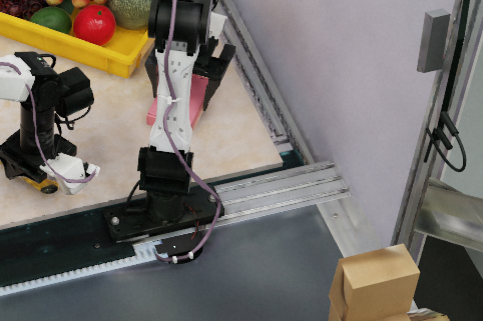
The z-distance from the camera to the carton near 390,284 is 7 ft.
